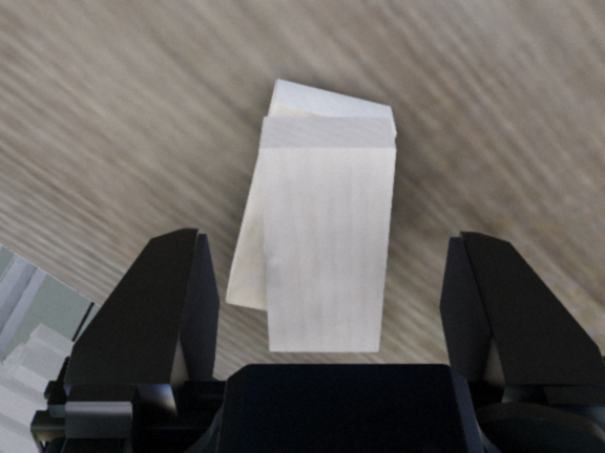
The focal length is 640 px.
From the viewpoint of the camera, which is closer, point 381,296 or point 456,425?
point 456,425

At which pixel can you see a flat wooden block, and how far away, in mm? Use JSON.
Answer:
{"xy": [317, 290], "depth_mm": 154}

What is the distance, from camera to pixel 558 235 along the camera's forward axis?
181 millimetres

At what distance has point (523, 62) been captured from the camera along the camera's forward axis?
0.499 ft

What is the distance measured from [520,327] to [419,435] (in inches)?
2.00

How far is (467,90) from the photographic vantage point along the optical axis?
0.513 ft

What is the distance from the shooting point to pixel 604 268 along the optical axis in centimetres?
18.7

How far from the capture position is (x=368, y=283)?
152 mm

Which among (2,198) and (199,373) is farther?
(2,198)

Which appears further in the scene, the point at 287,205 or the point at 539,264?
the point at 539,264

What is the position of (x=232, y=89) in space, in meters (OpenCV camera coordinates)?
(-0.017, -0.033, 0.157)

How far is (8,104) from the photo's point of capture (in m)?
0.161

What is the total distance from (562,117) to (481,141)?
0.80 inches

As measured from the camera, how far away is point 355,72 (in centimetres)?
15.4

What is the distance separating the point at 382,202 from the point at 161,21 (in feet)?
0.215

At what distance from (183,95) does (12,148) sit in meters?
0.048

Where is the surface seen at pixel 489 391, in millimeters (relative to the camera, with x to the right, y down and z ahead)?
(32, 28, 110)

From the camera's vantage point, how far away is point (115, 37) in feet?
0.494
